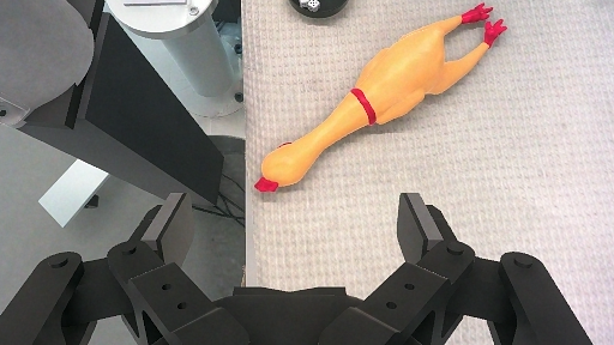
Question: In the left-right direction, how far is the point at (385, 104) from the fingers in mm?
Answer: 89 mm to the right

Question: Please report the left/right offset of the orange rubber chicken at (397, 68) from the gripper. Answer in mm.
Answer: 99 mm to the right

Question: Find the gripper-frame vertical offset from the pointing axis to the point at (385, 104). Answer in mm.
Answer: 34 mm down

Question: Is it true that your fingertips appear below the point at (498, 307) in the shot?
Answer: No

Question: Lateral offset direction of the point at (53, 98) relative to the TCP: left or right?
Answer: Left

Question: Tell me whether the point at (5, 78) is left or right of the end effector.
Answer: Left

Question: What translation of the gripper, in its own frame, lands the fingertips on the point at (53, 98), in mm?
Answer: 283 mm to the left, 36 mm down, 315 mm forward

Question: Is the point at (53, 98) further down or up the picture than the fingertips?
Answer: Up

